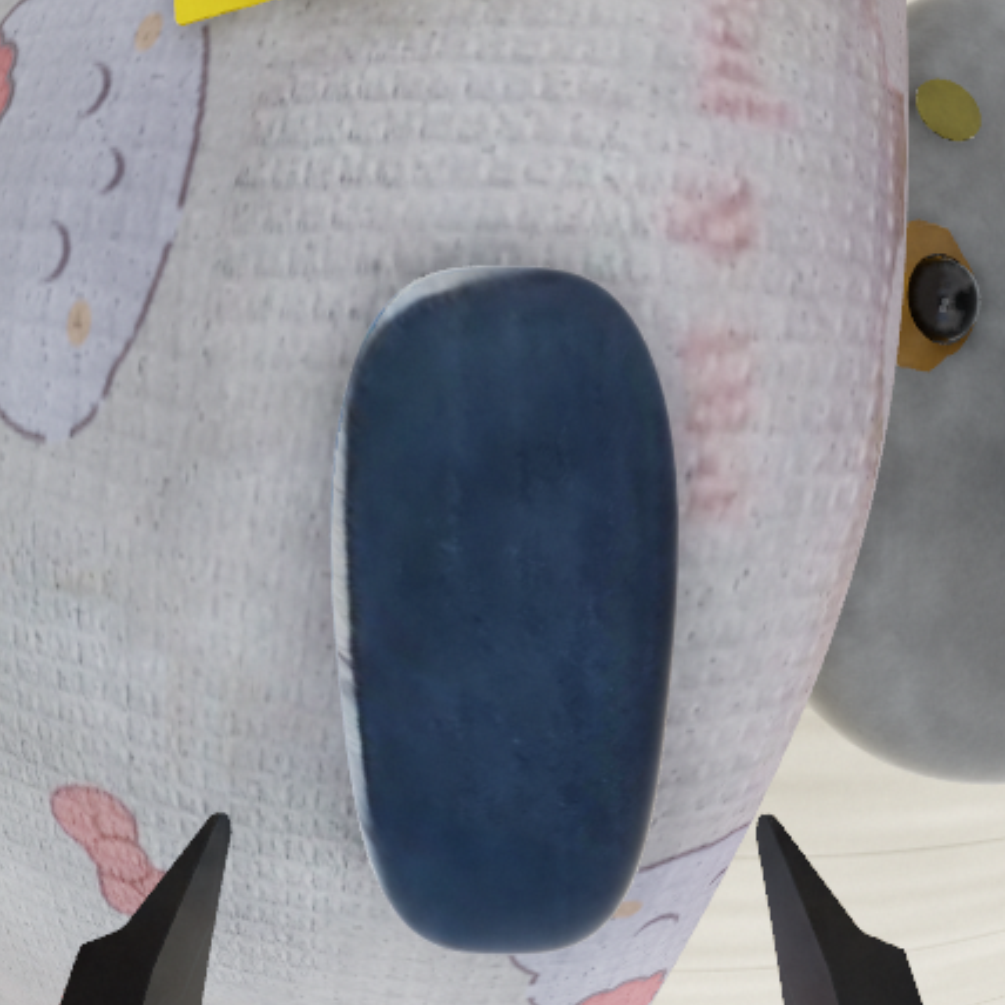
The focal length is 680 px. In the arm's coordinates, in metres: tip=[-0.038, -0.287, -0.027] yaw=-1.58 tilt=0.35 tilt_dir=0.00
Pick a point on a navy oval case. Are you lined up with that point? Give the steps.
Navy oval case: pixel (475, 496)
Spot straight below the gripper: (493, 761)
Offset right in the image: about -0.002 m
Offset up in the image: about 0.051 m
Image right, in the arm's axes = (cos(yaw), sin(yaw)) = (cos(-1.58), sin(-1.58)) = (-0.009, -1.000)
Image up, in the arm's axes = (-sin(yaw), cos(yaw)) = (1.000, -0.009)
Move = offset right * image right + offset up * image up = -0.002 * (-0.009, -1.000) + 0.051 * (1.000, -0.009) = (0.051, 0.002) m
Goal = tip + move = (-0.038, -0.287) + (0.051, 0.002) = (0.013, -0.285) m
Length of the move = sqrt(0.051^2 + 0.002^2) = 0.051 m
Lined up (within 0.02 m)? 0.051 >= 0.02, so no
